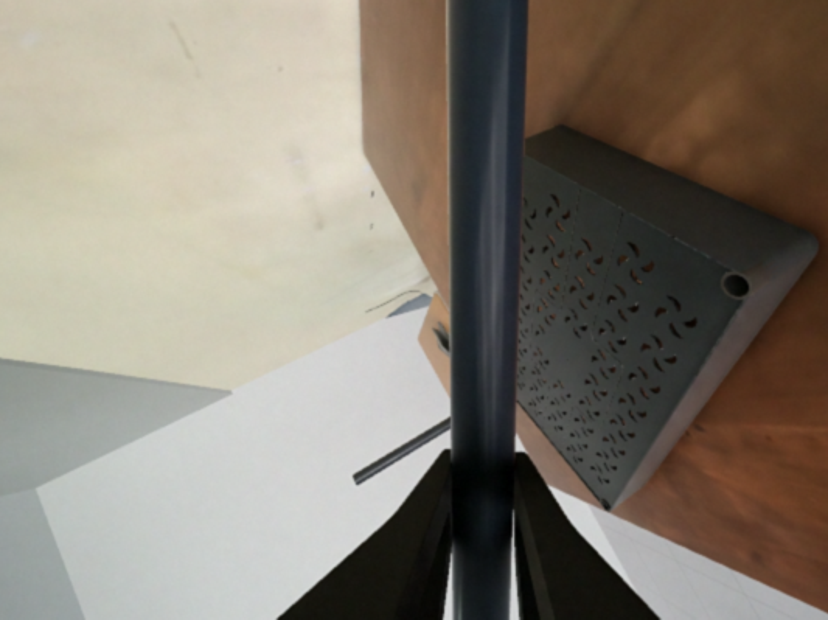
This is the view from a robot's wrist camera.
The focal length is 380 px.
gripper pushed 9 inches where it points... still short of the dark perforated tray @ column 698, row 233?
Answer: no
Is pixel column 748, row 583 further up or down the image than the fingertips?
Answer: In the image, pixel column 748, row 583 appears further down.
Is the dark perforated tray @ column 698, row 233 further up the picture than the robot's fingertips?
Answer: Yes.
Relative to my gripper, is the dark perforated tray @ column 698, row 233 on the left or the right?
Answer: Right, that's it.
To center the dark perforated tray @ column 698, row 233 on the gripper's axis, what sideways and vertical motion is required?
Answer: You'd move 4.8 inches to the right and 1.3 inches up.
